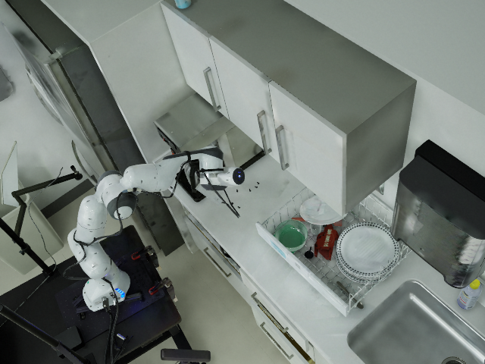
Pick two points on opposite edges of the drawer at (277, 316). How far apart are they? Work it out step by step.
True size ≈ 46.1 cm
Opposite edges: (241, 278), (309, 350)
Size in pixels = √((309 − 241)² + (350 − 278)²) = 99 px
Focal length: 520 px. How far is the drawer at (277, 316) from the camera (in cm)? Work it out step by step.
Distance from the camera = focal length × true size / size in pixels = 520 × 46.1 / 99 = 242.1 cm
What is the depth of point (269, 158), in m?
2.717
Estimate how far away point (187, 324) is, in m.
3.150
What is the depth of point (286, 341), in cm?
257.6
